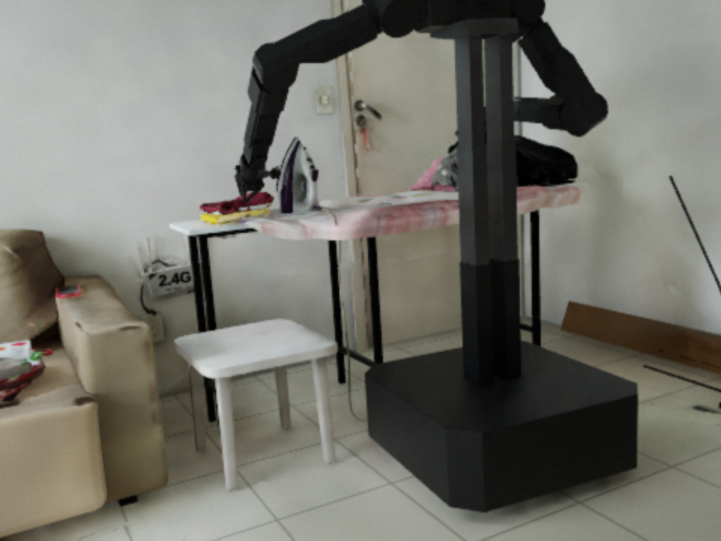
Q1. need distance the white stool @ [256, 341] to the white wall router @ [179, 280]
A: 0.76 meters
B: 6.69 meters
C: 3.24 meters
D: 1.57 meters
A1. A: 0.76 meters

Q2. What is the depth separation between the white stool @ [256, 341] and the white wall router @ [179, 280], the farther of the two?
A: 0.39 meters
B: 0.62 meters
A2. B: 0.62 meters

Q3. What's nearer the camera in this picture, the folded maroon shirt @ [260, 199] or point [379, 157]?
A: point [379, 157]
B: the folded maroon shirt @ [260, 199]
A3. B: the folded maroon shirt @ [260, 199]

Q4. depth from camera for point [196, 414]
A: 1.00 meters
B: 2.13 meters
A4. B: 2.13 meters

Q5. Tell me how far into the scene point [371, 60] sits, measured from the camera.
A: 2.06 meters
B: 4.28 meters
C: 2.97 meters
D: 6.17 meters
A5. C: 2.97 meters

